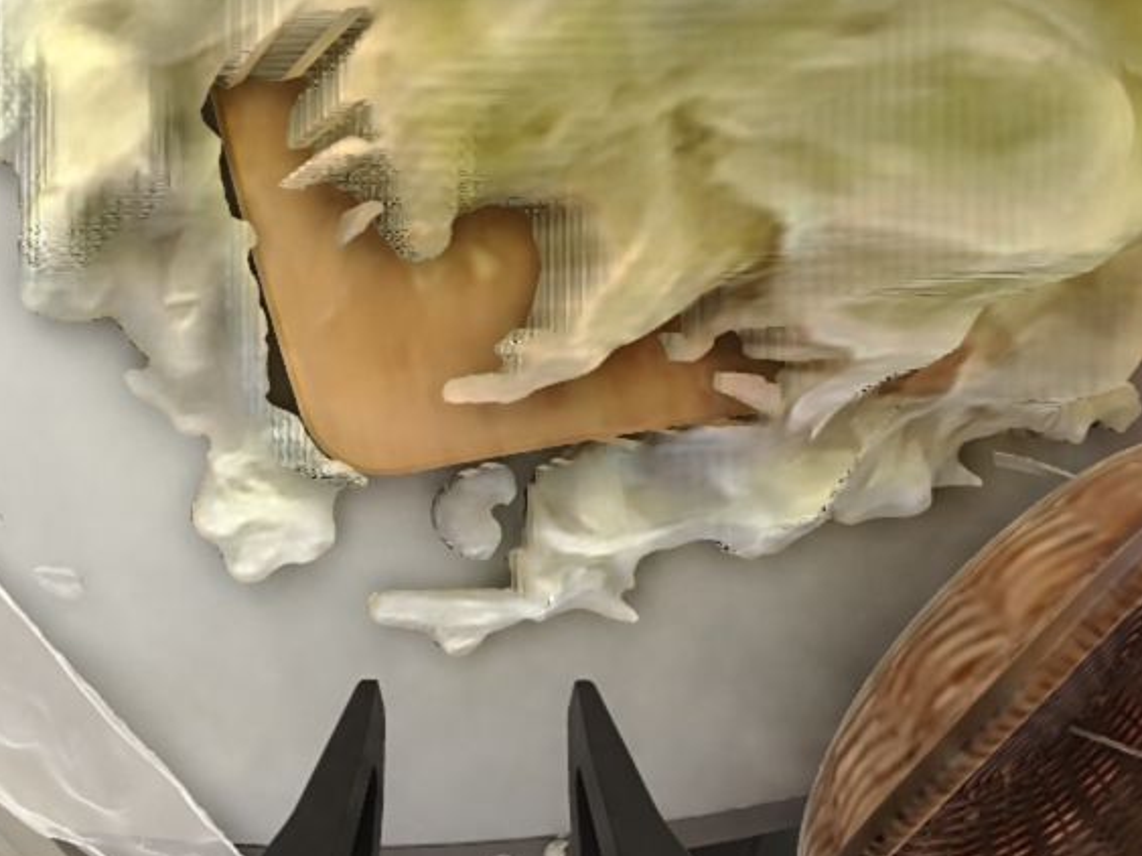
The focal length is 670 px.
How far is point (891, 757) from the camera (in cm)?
11.5
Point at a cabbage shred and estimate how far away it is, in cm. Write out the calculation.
Position in the image: (463, 518)
Edges: (456, 551), (486, 462)
Size in the image = √((486 − 456)² + (551 − 462)²) = 94 px
True size ≈ 2.1 cm
Distance = focal length × true size / size in the image = 670 × 2.1 / 94 = 15.0 cm
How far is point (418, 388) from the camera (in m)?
0.116
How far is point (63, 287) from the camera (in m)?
0.113
